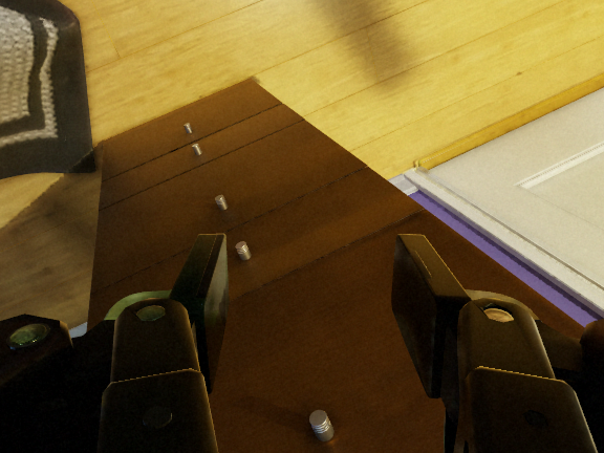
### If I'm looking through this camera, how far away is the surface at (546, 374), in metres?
0.065 metres or so.

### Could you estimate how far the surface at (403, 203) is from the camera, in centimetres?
I'd say 48.5 centimetres.

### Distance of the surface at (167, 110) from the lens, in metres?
1.060 metres or so.

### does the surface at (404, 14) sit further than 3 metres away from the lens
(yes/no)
no

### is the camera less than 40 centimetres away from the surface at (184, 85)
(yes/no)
no

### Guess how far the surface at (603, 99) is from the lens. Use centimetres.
Maybe 136.4 centimetres.

